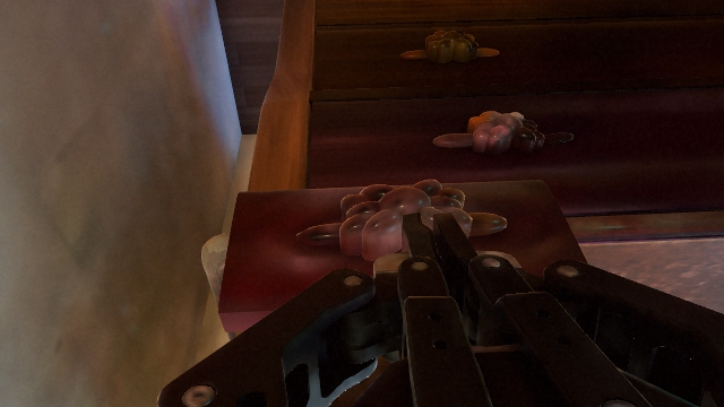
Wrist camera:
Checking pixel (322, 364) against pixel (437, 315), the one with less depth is pixel (437, 315).
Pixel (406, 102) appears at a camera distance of 50.1 cm.
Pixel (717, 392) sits 9.2 cm from the camera.
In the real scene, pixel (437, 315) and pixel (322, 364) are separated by 3.9 cm, point to point.
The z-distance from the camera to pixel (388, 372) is 9.6 cm.
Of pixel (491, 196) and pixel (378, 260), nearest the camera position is pixel (378, 260).
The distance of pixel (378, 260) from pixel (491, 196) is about 15.1 cm.
